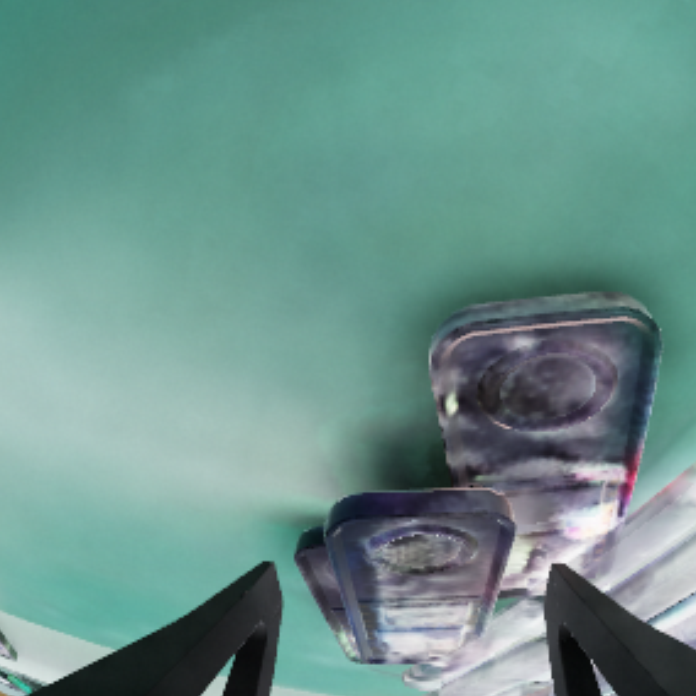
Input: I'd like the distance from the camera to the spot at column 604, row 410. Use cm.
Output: Close to 9.6 centimetres.
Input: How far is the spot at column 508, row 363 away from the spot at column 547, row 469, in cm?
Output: 3.5 centimetres or so.
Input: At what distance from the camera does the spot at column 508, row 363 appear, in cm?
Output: It's roughly 9.1 centimetres from the lens.
